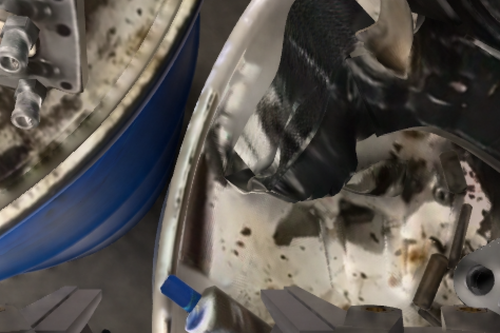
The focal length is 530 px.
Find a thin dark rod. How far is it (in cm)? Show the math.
Location: (465, 210)
Endpoints: (451, 269), (467, 203)
Span in pixels = √((467 − 451)² + (269 − 203)²) = 68 px
Real span ≈ 3.6 cm
Depth = focal length × real span ÷ span in pixels = 530 × 3.6 ÷ 68 = 28.1 cm
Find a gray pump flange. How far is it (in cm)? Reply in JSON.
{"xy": [10, 21], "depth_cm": 21.6}
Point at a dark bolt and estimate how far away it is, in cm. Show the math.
Location: (425, 294)
Endpoints: (420, 307), (441, 254)
Span in pixels = √((441 − 420)² + (307 − 254)²) = 57 px
Real span ≈ 3.0 cm
Depth = focal length × real span ÷ span in pixels = 530 × 3.0 ÷ 57 = 27.9 cm
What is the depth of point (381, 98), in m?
0.244
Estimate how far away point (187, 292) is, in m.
0.249
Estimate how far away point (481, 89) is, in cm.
23.4
